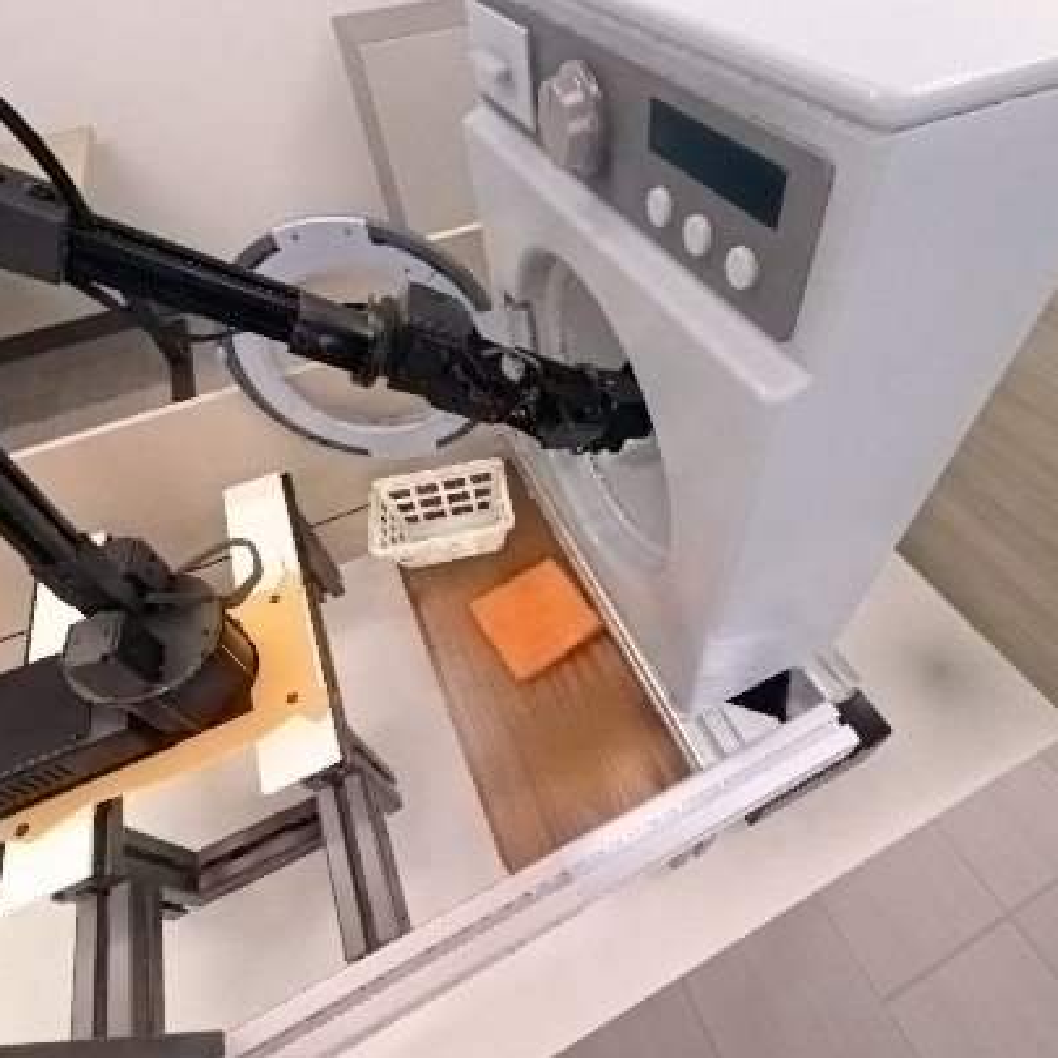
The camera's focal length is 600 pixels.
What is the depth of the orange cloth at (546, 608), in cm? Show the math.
True size ≈ 10.2 cm
Opposite edges: (494, 644), (577, 588)
Apparent size = √((577 − 494)² + (644 − 588)²) = 100 px
Distance from the camera = focal length × true size ÷ apparent size = 600 × 10.2 ÷ 100 = 61.2 cm
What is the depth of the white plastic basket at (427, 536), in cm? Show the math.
True size ≈ 15.0 cm
Opposite edges: (368, 528), (510, 501)
Apparent size = √((510 − 368)² + (528 − 501)²) = 145 px
Distance from the camera = focal length × true size ÷ apparent size = 600 × 15.0 ÷ 145 = 62.1 cm
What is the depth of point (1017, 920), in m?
1.137
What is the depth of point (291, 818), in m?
0.558
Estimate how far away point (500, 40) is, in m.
0.360
